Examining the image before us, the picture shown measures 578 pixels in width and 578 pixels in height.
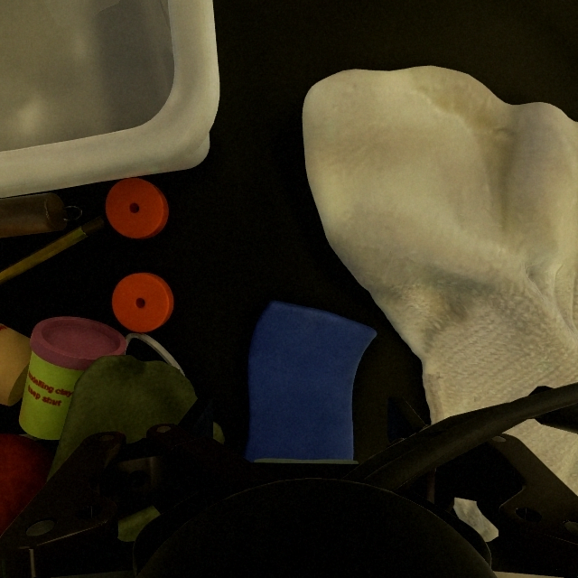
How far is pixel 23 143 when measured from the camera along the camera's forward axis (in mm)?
233

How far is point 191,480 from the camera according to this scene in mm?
122

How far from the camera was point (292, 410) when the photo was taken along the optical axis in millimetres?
232

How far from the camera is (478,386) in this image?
226mm

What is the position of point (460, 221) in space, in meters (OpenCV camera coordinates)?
(0.094, -0.037, 0.215)

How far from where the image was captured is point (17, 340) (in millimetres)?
222

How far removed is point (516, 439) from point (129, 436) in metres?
0.174

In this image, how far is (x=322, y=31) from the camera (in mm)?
235

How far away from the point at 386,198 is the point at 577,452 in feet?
0.620

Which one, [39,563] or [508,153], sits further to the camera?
[508,153]

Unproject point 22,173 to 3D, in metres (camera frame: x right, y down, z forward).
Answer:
(-0.097, -0.042, 0.143)

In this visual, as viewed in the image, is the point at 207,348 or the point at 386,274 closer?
the point at 386,274

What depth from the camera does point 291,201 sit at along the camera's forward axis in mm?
241

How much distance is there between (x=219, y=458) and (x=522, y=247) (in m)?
0.190

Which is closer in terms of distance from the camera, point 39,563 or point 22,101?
point 39,563

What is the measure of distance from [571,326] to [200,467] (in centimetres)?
22.0

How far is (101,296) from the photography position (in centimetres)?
24.4
